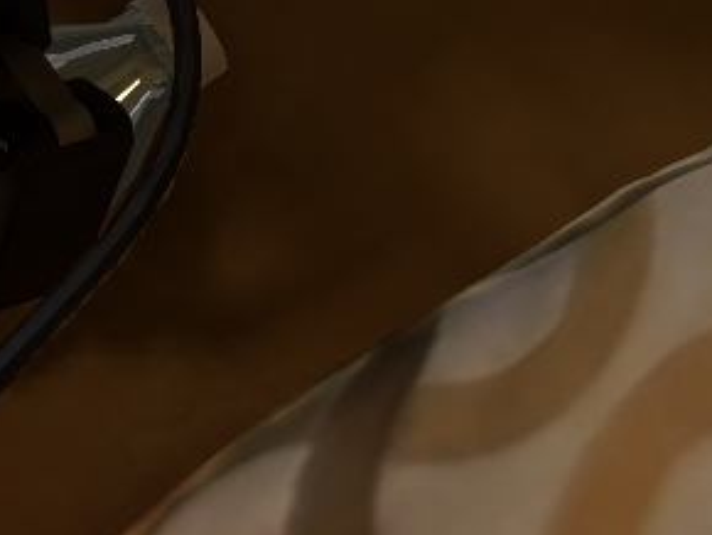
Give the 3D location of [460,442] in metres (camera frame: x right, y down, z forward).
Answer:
(0.023, 0.038, 0.372)

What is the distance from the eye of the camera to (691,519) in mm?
330

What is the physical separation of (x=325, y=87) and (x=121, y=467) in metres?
0.127

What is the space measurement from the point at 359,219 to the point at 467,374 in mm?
116

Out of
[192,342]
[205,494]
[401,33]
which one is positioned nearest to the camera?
[205,494]

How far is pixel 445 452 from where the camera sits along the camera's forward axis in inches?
14.67

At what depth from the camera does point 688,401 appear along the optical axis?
34.4 centimetres

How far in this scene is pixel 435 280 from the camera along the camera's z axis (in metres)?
0.492

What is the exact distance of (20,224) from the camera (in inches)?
13.90

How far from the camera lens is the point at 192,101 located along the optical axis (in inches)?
10.47

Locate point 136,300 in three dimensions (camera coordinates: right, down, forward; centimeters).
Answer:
(-6.1, 0.9, 47.0)

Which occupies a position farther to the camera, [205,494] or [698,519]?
[205,494]

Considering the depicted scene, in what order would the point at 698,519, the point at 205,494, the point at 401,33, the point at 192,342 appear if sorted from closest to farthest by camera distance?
1. the point at 698,519
2. the point at 205,494
3. the point at 192,342
4. the point at 401,33

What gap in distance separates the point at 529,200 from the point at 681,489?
0.609 feet

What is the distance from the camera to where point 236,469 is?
404 mm

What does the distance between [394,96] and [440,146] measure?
0.020 metres

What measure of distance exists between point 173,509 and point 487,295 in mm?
90

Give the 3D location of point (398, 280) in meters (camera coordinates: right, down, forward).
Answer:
(0.012, 0.004, 0.489)

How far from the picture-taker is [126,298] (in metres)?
0.470

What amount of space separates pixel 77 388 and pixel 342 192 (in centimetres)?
9.5

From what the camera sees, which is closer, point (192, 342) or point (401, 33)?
point (192, 342)

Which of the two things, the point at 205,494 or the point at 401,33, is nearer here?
the point at 205,494

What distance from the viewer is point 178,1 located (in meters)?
0.281
